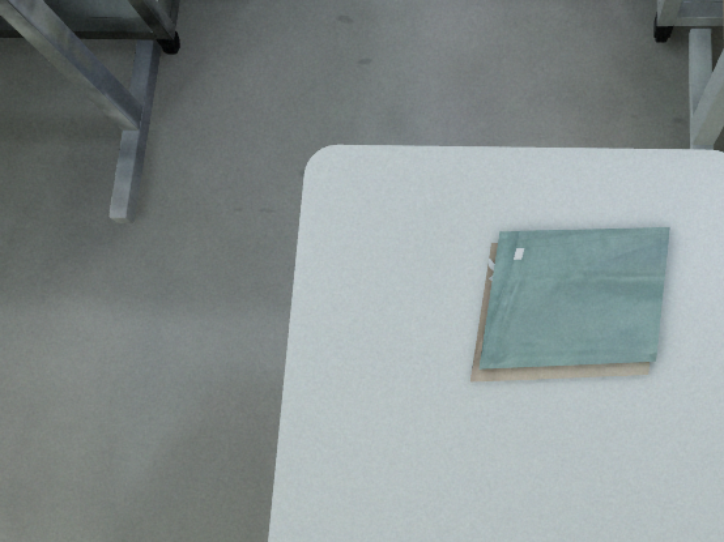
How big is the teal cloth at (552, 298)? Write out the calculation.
Actual span ≈ 22.1 cm
Edges: (489, 300), (662, 295)
Apparent span = sqrt((662 - 489)^2 + (300 - 295)^2) = 173 px
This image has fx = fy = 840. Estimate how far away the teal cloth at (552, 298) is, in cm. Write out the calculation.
Distance = focal length * actual span / apparent span = 840 * 22.1 / 173 = 107.3 cm
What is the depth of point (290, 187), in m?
2.136
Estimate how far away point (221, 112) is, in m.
2.205
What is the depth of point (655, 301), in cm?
106.6
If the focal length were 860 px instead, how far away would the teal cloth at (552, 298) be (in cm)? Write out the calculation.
Distance = focal length * actual span / apparent span = 860 * 22.1 / 173 = 109.9 cm
